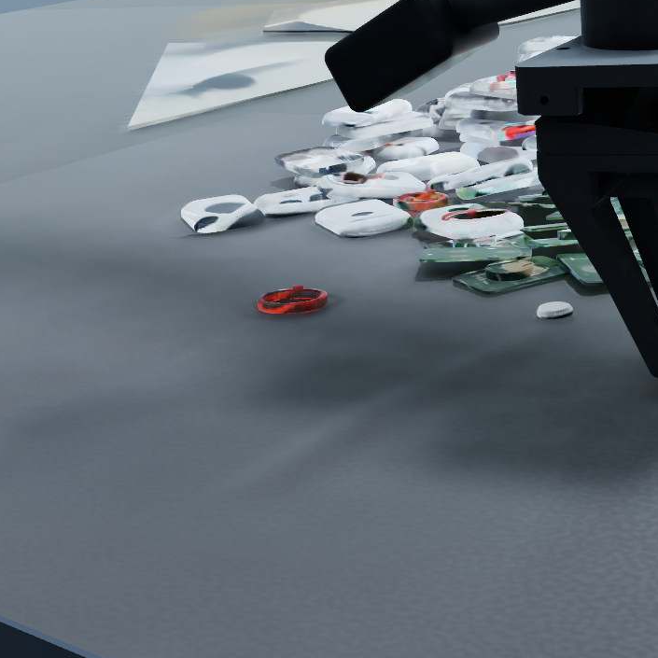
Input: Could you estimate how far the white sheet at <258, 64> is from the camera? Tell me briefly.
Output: The white sheet at <258, 64> sits about 50.3 in away.
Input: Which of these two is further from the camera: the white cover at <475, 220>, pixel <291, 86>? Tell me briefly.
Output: Looks like pixel <291, 86>.
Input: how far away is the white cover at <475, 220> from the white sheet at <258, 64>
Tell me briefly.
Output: ~26.9 in
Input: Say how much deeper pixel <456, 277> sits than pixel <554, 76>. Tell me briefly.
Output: Depth difference is 7.9 in.
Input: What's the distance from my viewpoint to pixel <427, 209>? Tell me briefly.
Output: Roughly 27.6 in.
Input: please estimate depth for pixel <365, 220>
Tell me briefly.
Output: Approximately 26.6 in.
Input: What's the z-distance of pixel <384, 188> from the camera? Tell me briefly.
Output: Somewhere near 28.8 in.
